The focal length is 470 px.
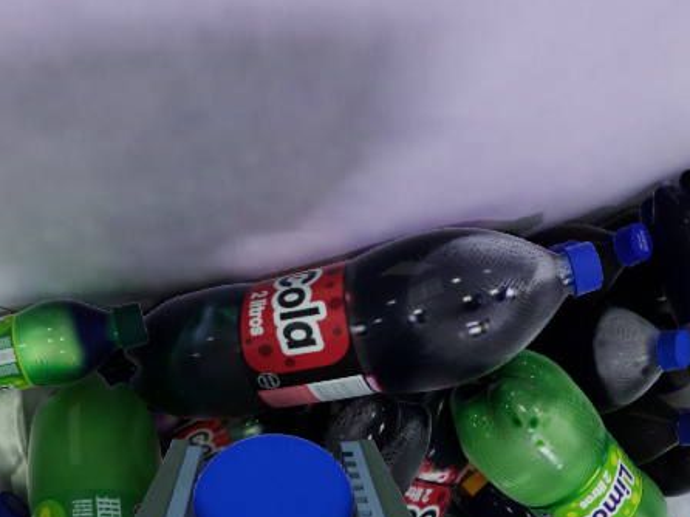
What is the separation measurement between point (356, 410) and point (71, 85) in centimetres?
26.9

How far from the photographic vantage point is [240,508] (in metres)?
0.07

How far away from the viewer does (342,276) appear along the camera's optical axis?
0.28 meters

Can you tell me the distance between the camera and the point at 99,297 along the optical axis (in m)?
0.29

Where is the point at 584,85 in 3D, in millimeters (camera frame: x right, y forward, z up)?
(75, 124, 50)

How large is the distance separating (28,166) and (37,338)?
0.631 ft

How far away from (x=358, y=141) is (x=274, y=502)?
0.10m

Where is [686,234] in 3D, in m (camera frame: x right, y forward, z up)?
(0.259, 0.291, 0.011)

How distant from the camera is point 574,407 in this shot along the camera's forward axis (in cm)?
29.7

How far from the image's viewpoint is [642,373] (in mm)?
311

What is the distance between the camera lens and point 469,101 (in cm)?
12.1

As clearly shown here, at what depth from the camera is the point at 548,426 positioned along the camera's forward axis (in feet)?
0.94

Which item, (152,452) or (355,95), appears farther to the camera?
(152,452)

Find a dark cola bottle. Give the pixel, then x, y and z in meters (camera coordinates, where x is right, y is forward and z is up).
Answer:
(327, 328), at (-0.010, 0.266, -0.040)

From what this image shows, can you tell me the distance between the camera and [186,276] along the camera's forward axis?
0.885ft

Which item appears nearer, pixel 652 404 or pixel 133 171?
pixel 133 171

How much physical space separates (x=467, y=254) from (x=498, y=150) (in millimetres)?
94

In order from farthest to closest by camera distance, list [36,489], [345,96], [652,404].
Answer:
[652,404] > [36,489] > [345,96]
